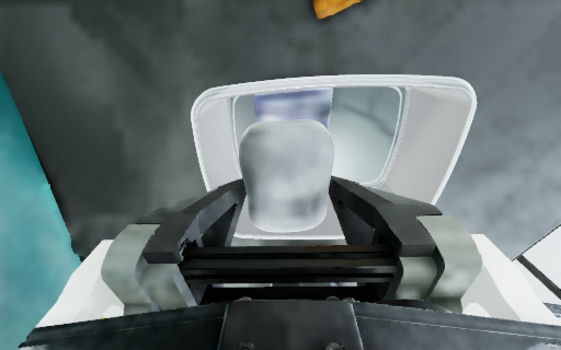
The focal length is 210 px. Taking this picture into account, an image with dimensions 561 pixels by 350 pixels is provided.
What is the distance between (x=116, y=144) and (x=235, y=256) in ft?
0.806

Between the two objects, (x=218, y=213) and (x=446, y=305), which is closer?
(x=446, y=305)

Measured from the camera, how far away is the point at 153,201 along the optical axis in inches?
11.32

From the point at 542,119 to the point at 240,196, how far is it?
1.068 ft

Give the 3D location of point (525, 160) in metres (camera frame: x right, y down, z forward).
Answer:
(0.292, -0.018, 0.247)

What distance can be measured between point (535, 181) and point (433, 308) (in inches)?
13.38

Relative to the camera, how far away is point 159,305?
3.15 inches

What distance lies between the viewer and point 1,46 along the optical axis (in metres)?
0.189

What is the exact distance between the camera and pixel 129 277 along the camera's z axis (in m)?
0.068

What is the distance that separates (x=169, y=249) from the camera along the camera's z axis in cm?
7.1

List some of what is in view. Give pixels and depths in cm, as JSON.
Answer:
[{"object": "mouse", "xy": [268, 170], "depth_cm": 12.1}]

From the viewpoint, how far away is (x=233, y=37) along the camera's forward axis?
0.184m

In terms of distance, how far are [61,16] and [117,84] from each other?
60 mm

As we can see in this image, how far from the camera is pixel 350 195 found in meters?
0.112

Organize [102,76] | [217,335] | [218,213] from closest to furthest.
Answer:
[217,335] < [218,213] < [102,76]

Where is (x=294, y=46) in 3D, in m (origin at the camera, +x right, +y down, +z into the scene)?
(0.012, -0.116, 0.187)

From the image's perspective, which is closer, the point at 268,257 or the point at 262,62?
the point at 268,257

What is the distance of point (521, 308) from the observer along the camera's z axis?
6.0 cm
